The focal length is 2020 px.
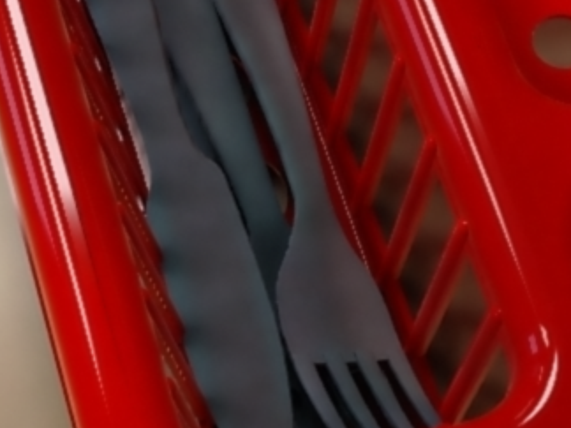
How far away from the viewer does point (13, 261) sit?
1.286ft

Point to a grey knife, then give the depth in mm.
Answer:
[233, 312], 368 mm

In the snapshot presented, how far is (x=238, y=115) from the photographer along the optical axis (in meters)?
0.387

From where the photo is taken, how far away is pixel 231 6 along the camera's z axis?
39.8 cm

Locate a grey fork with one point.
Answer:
(349, 312)

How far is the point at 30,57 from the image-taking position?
1.081ft

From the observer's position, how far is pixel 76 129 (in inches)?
12.81

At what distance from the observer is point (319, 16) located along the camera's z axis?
381mm

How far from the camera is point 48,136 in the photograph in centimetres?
32.3

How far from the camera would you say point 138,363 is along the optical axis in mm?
308
